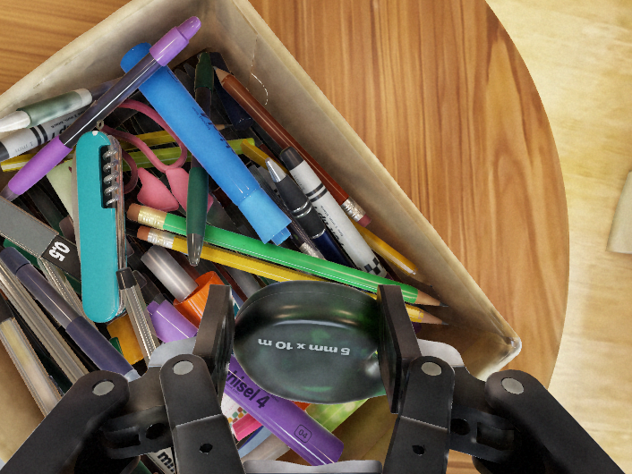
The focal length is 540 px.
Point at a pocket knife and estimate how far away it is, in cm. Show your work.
Location: (106, 201)
Edges: (94, 130), (103, 321)
Size in pixels = √((103 - 94)² + (321 - 130)²) = 191 px
True size ≈ 9.1 cm
Depth = focal length · true size / size in pixels = 540 · 9.1 / 191 = 25.7 cm
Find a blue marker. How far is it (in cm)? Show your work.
Location: (206, 140)
Edges: (186, 147), (213, 124)
Size in pixels = √((213 - 186)² + (147 - 124)²) = 35 px
True size ≈ 1.8 cm
Depth = focal length · true size / size in pixels = 540 · 1.8 / 35 = 27.8 cm
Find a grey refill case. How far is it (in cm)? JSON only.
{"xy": [65, 251], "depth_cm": 27.2}
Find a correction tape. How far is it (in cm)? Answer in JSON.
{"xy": [307, 352], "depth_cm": 18.0}
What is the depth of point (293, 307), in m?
0.172
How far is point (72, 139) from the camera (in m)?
0.266
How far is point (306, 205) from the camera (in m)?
0.277
